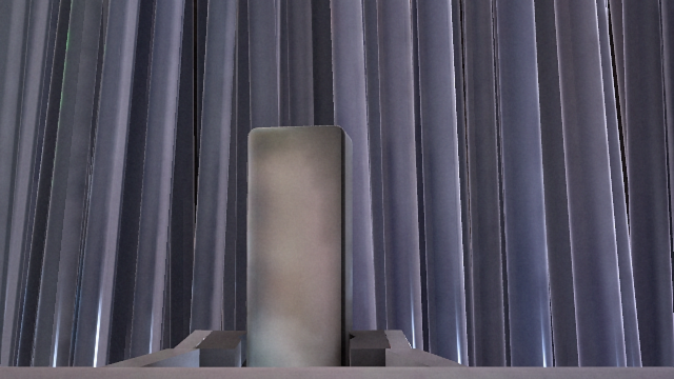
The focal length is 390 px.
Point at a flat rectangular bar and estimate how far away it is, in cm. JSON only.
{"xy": [314, 225], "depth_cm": 10.0}
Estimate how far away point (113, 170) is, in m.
0.134
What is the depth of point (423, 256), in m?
0.143
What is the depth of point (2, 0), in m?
0.137
